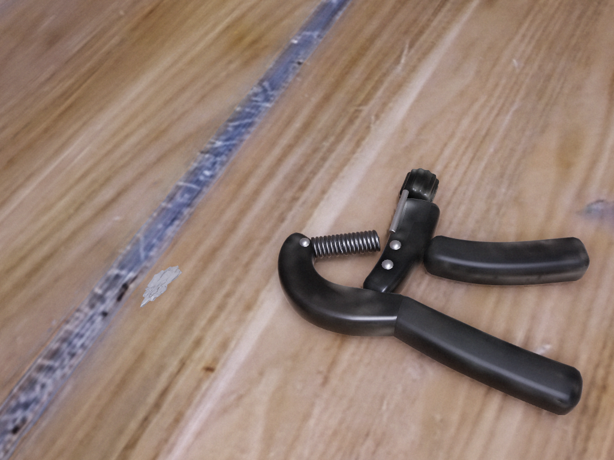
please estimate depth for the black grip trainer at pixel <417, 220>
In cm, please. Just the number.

32.3

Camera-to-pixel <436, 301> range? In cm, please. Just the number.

31.9

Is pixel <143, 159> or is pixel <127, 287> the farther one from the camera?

pixel <143, 159>

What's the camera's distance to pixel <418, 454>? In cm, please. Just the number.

27.7

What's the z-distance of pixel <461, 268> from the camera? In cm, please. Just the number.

30.9

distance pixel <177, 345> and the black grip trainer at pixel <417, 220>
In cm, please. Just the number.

13.7

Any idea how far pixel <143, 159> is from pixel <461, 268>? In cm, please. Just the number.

20.2

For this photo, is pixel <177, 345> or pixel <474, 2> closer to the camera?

pixel <177, 345>

